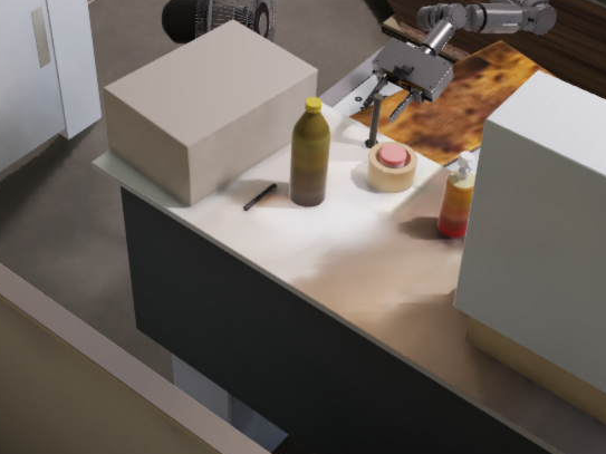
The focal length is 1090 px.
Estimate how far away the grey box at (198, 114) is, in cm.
241.2
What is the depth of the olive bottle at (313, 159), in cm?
223.6
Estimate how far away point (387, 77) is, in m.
2.454
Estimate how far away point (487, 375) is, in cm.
201.7
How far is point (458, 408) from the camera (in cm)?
207.9
